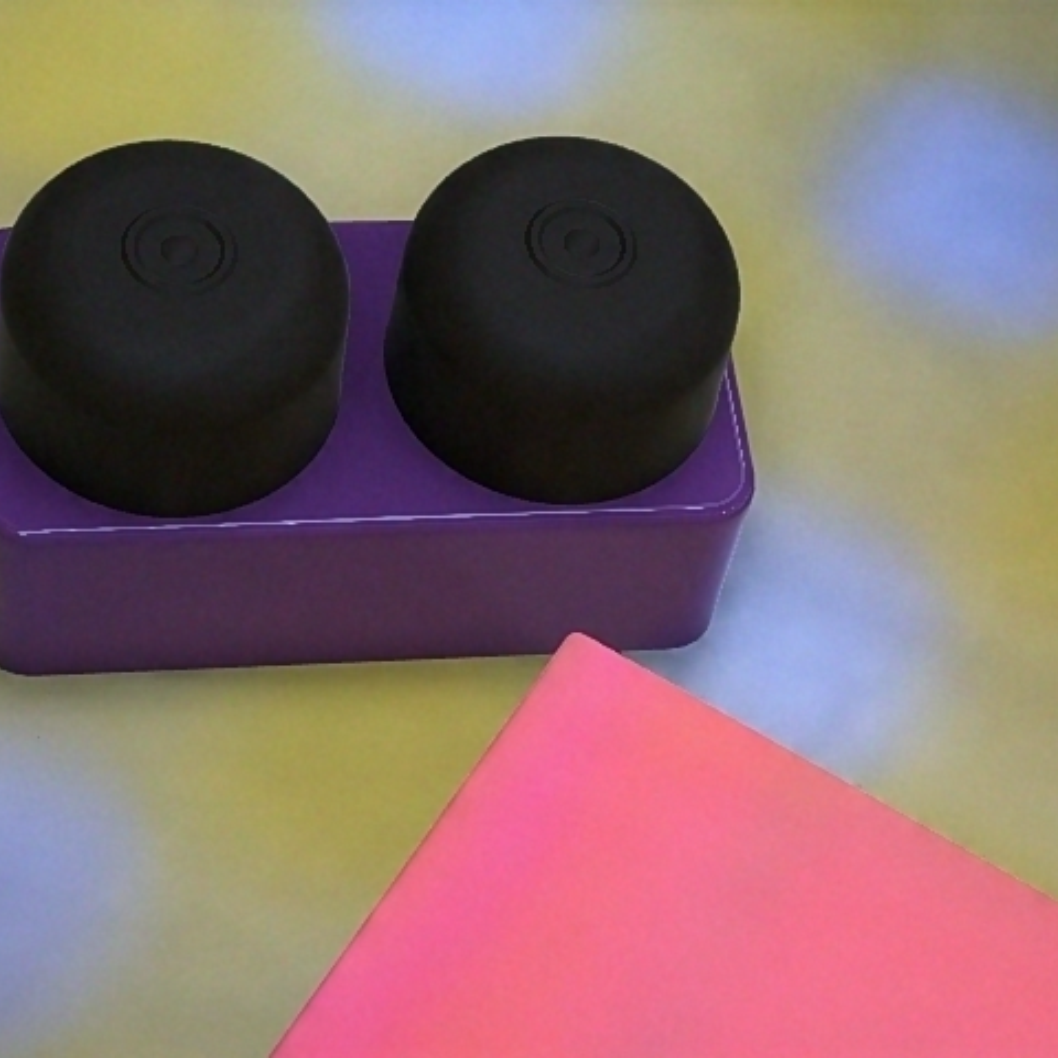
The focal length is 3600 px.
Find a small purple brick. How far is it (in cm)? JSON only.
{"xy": [267, 375], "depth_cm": 28.1}
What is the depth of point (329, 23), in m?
0.349
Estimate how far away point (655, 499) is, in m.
0.299
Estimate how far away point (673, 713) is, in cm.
23.7
